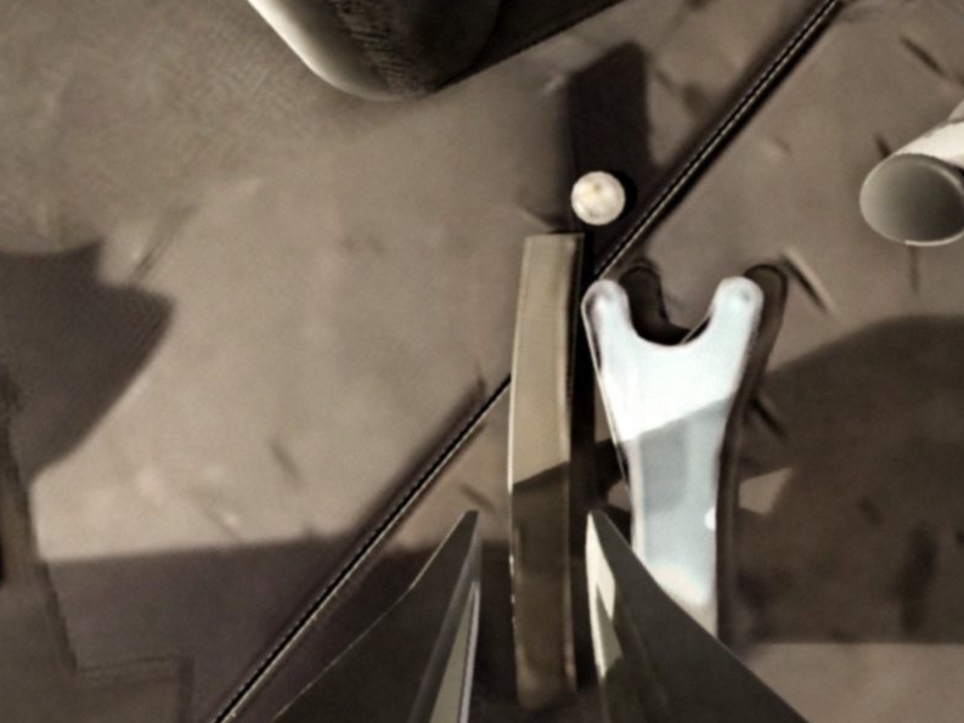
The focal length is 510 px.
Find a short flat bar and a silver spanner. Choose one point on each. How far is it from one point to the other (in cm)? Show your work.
Short flat bar: pixel (536, 508), depth ≈ 12.1 cm
Silver spanner: pixel (672, 538), depth ≈ 12.2 cm
Gap in the image plane ≈ 3.4 cm
Depth gap = 12.2 - 12.1 = 0.1 cm
Distance = √(gap in the image plane² + depth gap²) = √(3.4² + 0.1²) = 3.4 cm
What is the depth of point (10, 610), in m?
0.129
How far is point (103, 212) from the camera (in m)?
0.131
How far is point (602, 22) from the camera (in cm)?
13.1
